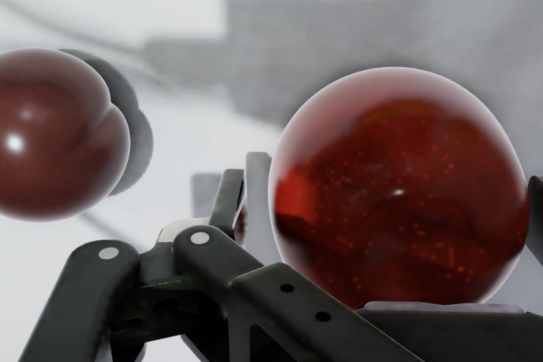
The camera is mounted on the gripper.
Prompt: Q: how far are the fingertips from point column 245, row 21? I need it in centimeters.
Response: 6.9 centimetres

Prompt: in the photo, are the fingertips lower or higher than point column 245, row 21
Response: lower

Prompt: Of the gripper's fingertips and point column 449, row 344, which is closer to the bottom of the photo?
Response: point column 449, row 344

